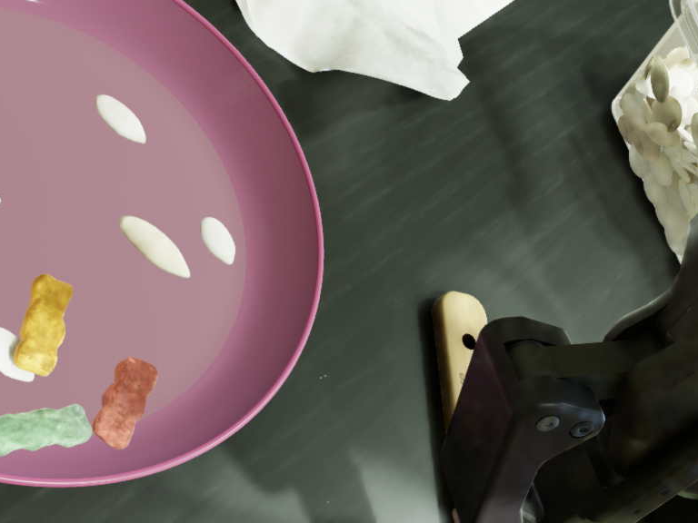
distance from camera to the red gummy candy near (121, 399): 32.2 cm.
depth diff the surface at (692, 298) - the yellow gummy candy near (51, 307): -7.1 cm.
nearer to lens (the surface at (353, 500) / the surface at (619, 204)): The surface at (353, 500).
